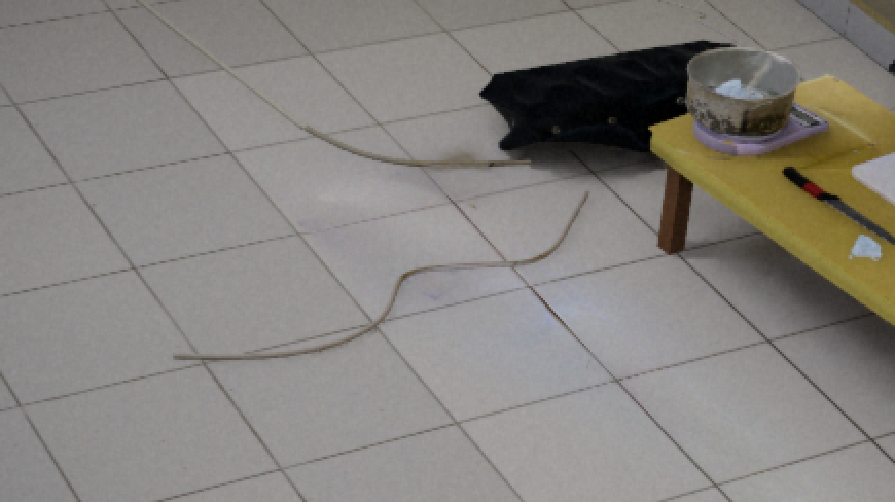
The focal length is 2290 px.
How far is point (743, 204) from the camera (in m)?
3.840
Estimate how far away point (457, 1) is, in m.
4.833
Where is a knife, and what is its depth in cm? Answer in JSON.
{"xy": [840, 206], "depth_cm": 384.0}
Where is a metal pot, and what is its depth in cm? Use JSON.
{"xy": [752, 114], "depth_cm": 390.4}
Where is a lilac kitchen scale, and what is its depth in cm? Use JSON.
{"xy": [803, 122], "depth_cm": 403.1}
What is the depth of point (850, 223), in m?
3.813
